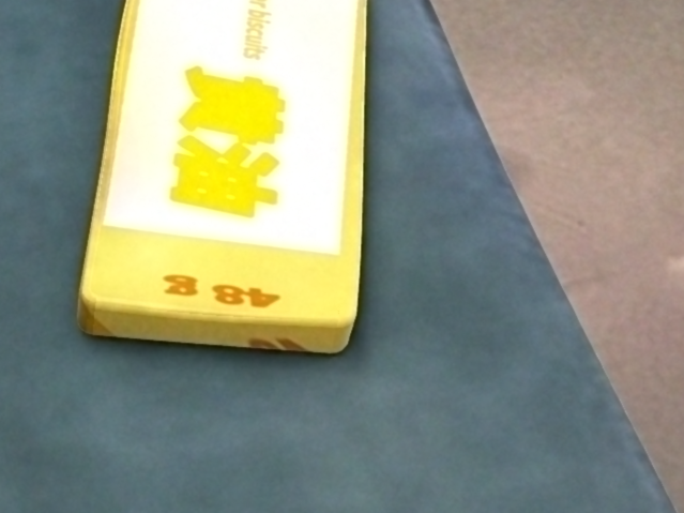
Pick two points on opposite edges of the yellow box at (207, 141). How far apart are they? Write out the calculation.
True size: about 7.7 cm
Edge pixels: (106, 134), (362, 154)
Size in pixels = sqrt((362 - 106)^2 + (154 - 134)^2) = 257 px
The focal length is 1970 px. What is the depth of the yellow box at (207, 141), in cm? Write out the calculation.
Depth = focal length * true size / size in pixels = 1970 * 7.7 / 257 = 59.0 cm
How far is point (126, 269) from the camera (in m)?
0.56
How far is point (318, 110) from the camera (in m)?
0.60
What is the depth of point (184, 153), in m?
0.59
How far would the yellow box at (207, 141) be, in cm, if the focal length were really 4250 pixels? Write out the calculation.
Depth = focal length * true size / size in pixels = 4250 * 7.7 / 257 = 127.3 cm
